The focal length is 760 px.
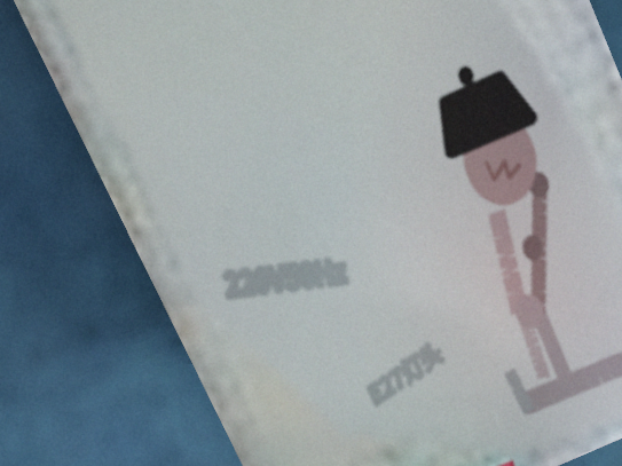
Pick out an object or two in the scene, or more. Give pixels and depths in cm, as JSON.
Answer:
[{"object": "white box", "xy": [447, 165], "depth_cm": 15.0}]

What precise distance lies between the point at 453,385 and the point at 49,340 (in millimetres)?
155

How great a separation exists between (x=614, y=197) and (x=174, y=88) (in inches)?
3.56

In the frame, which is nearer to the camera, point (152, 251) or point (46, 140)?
point (152, 251)

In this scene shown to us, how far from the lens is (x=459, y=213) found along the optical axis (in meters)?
0.151

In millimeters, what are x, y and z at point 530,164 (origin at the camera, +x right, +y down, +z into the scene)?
(44, -14, 148)

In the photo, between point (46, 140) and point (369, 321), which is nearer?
point (369, 321)

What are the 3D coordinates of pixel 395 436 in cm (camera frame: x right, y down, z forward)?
(1.8, 4.2, 15.8)

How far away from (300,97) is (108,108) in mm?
38

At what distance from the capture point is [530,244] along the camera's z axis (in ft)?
0.492

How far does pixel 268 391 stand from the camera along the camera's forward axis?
6.29 inches

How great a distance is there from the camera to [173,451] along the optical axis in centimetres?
26.1

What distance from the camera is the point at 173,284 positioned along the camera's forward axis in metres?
0.159

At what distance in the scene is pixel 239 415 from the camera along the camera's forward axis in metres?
0.161

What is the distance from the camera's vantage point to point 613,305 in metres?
0.149

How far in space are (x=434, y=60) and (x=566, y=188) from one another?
3.7 cm

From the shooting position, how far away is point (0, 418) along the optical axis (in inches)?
10.48

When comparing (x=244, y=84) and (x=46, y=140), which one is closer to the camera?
(x=244, y=84)
